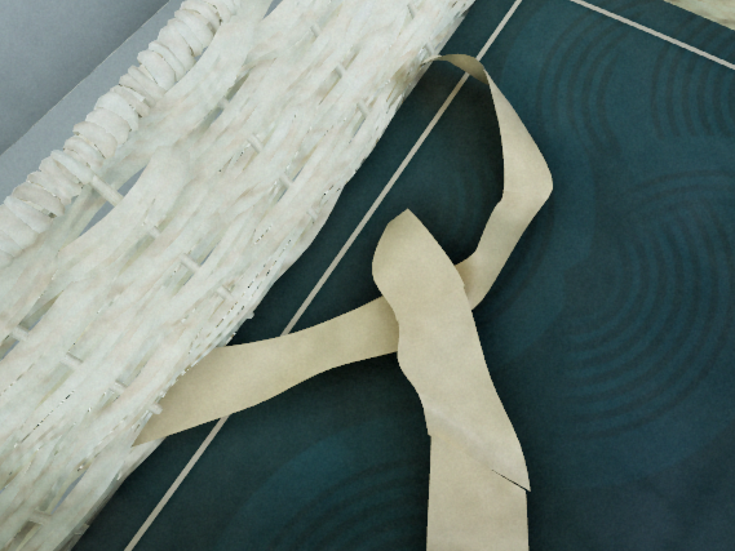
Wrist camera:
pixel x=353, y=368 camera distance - 14.6 cm
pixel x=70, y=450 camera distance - 13.7 cm
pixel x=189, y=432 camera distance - 14.9 cm
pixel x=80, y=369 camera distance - 13.2 cm
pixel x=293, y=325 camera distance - 15.4 cm
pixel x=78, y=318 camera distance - 12.9 cm
